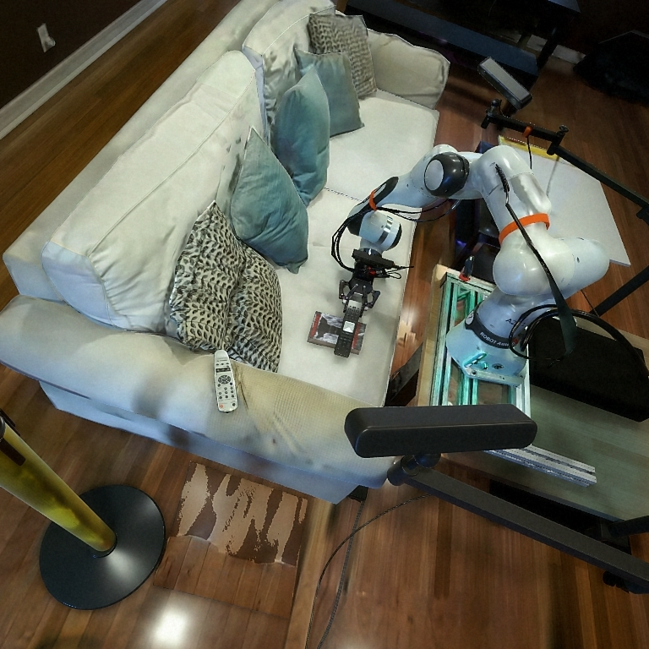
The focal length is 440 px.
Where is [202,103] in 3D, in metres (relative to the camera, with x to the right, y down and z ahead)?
(-0.378, -0.683, 1.354)

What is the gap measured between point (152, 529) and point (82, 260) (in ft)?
3.061

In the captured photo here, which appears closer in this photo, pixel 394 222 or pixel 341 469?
pixel 341 469

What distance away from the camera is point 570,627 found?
5.168 ft

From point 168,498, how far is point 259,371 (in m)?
0.703

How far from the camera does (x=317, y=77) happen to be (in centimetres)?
174.0

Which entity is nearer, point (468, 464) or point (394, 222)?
point (468, 464)

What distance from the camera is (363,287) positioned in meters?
1.430

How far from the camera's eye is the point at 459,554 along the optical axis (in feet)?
5.325

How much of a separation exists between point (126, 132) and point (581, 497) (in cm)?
156.2

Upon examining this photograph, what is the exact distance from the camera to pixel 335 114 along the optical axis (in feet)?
6.438

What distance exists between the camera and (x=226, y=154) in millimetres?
1426

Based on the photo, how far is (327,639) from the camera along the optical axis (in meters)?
1.388

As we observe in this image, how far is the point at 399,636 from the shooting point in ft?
4.713

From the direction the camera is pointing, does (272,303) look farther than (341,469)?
Yes

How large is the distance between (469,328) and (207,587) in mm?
1124

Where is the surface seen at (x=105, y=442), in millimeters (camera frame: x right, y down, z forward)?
(-777, 418, 1551)
